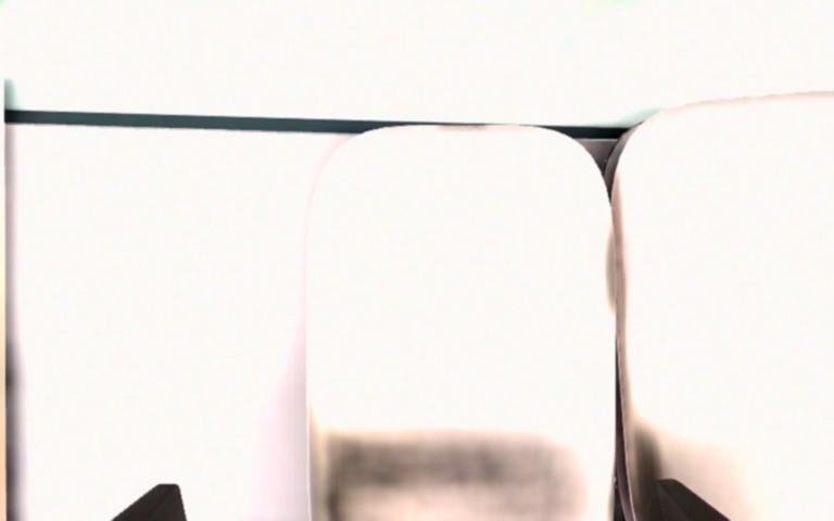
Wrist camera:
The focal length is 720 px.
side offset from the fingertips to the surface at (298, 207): left: 0.026 meters
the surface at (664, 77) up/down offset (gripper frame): up: 0.046 meters
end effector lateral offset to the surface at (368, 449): left: 0.008 meters
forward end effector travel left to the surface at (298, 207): 0.070 meters
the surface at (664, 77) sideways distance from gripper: right: 0.055 meters
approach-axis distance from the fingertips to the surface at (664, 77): 0.081 meters
